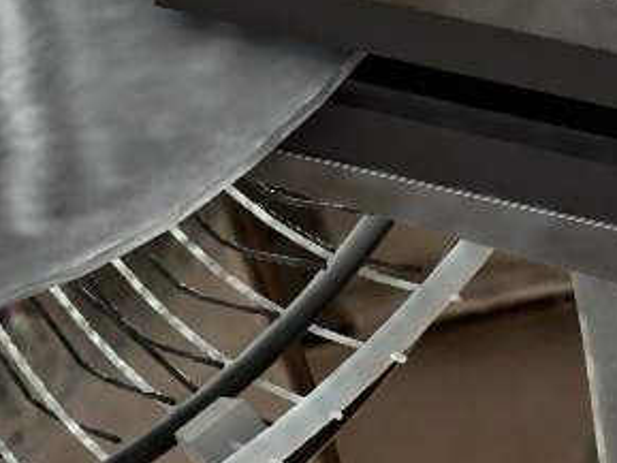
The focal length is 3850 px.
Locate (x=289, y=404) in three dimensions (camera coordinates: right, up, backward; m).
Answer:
(-0.004, -0.034, -0.766)

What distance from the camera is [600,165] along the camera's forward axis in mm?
405

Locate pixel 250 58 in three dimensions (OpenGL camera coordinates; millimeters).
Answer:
(-6, 18, -410)

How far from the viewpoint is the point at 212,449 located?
0.645m

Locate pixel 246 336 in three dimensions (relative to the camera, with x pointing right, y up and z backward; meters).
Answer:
(-0.012, -0.021, -0.764)

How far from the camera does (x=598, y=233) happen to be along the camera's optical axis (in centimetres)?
40.9

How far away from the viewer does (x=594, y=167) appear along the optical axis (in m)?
0.405

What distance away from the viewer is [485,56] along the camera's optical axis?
40.1cm

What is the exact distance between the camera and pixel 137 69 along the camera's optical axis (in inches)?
16.06

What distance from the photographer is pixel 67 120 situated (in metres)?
0.401

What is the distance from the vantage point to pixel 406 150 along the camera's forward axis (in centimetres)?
41.3

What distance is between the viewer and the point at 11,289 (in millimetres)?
383
